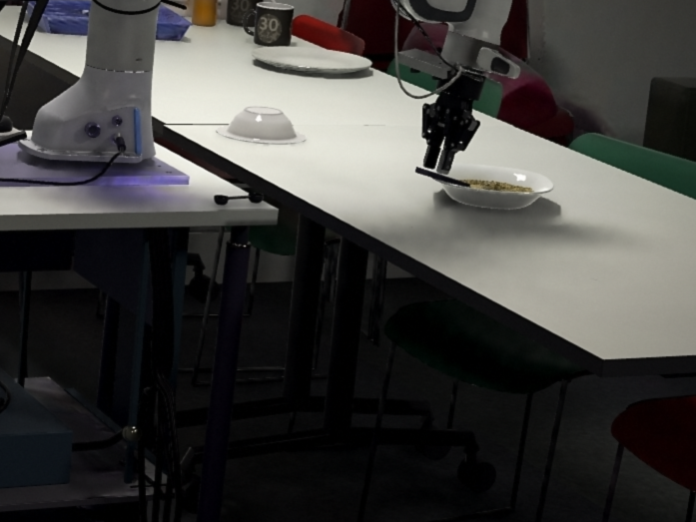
- Taking 8 ft as the threshold, is the spot at pixel (x=241, y=215) beyond it from the camera?
- yep
- Determine whether the red chair at (x=679, y=444) or the spot at pixel (x=344, y=438) is closer to the camera. Answer in a sentence.
- I'd say the red chair at (x=679, y=444).
- I'm trying to tell which is farther from the camera, the large white plate at (x=320, y=65) or the green chair at (x=507, y=370). Tell me briefly.
- Farther: the large white plate
- Depth to the white dish at (x=464, y=194), please. Use feet. Tell me briefly.
- Maybe 13.2 ft.
- how far apart the spot at pixel (x=311, y=86) and the large white plate at (x=320, y=65)
Use feet. Tell me briefly.
- ~0.8 ft
- In this picture, how far from the camera is the white bowl at (x=245, y=123)? Use feet. Tell me briefly.
- About 14.5 ft.
- Let me check the distance from the green chair at (x=507, y=370) to the white dish at (x=464, y=194). Use feet. Tell me briefly.
- 1.2 ft or so.
- how much behind the spot at pixel (x=54, y=452) is the spot at pixel (x=409, y=310)
Use feet. Answer in a sentence.
- The spot at pixel (x=409, y=310) sits 2.3 ft further back.
